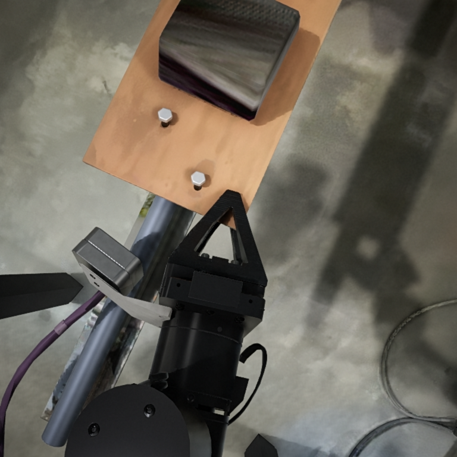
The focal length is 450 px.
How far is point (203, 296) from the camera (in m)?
0.27
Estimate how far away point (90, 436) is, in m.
0.20
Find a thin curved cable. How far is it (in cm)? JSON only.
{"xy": [416, 416], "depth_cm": 109.4}
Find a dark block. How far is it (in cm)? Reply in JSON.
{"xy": [232, 48], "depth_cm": 30.5}
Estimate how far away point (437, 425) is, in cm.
108.6
